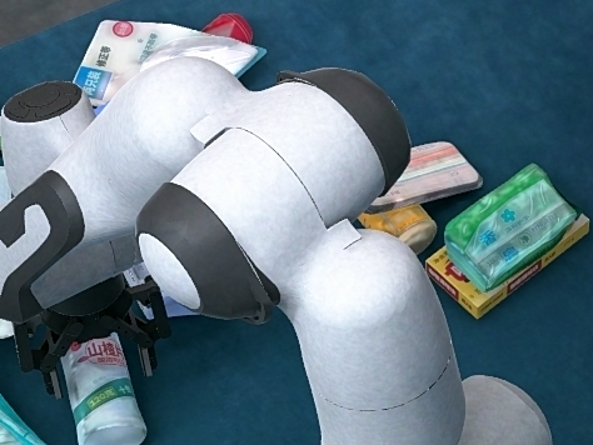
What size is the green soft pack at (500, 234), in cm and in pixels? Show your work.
Real span ~ 12.4 cm
Endpoints: (457, 267), (559, 191)
Span in pixels = sqrt((559 - 457)**2 + (267 - 191)**2) = 127 px
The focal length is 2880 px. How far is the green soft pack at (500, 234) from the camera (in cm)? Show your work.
Distance from the camera = focal length * real span / span in pixels = 2880 * 12.4 / 127 = 281.2 cm
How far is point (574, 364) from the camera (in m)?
2.752
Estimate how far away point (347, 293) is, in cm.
204.1
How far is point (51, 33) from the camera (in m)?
2.990
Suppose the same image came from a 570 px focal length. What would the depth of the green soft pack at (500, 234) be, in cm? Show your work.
Distance from the camera = focal length * real span / span in pixels = 570 * 12.4 / 127 = 55.7 cm
